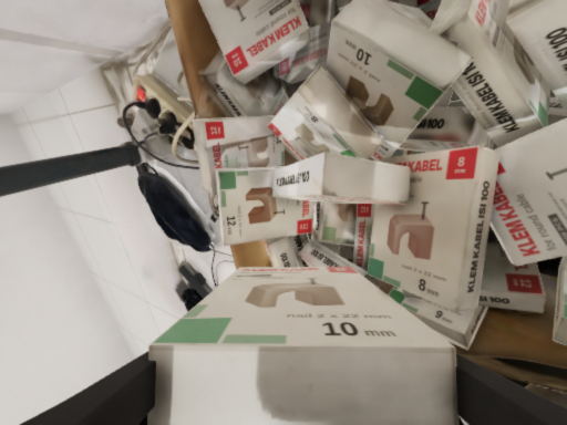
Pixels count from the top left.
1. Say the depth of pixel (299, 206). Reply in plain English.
Close to 9.2 inches.
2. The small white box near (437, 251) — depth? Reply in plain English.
That's 5.5 inches.
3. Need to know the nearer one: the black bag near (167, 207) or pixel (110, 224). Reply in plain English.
The closer one is the black bag near (167, 207).
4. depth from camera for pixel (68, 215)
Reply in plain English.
It's roughly 47.6 inches from the lens.
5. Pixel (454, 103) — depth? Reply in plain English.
That's 9.9 inches.
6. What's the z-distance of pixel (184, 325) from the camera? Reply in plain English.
I'd estimate 2.4 inches.
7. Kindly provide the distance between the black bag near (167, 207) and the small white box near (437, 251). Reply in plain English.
Best guess: 21.4 inches.
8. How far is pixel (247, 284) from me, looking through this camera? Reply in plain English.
Depth: 3.9 inches.
